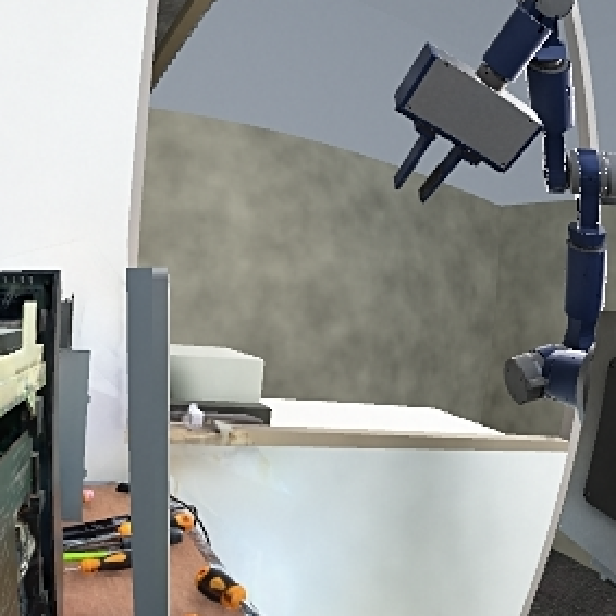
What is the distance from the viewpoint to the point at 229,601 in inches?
17.36

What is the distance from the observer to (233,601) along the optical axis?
442 mm

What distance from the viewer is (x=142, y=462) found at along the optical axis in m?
0.067

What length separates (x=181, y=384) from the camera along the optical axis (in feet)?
3.501

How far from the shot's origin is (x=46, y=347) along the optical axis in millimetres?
332

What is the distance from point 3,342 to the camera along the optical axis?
0.836 feet

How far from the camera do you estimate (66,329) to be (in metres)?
0.735

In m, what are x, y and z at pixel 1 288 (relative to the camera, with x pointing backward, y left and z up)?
(-0.310, 0.204, 0.022)

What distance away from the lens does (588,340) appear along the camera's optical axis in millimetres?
777

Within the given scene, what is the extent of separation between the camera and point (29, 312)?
0.862 ft

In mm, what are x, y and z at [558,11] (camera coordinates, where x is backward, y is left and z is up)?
(-466, -283, 327)

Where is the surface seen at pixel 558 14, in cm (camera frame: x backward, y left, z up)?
(-47.0, -28.4, 32.6)
